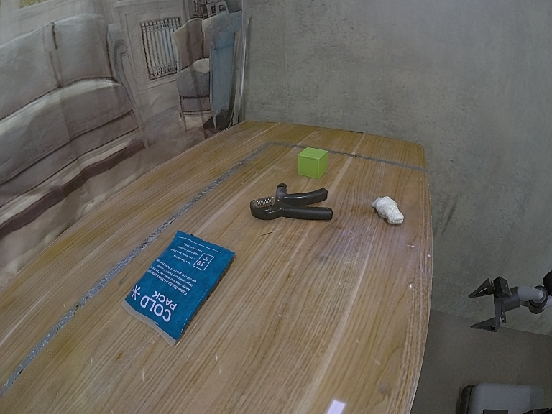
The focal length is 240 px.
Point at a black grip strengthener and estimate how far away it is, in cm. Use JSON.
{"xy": [285, 207], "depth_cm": 42.9}
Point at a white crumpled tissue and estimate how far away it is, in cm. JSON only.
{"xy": [384, 208], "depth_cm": 40.3}
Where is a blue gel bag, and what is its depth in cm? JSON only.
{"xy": [167, 282], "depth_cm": 30.5}
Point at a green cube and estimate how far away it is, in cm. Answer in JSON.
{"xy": [310, 165], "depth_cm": 53.8}
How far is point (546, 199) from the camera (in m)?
0.498
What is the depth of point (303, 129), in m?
0.857
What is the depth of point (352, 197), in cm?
48.0
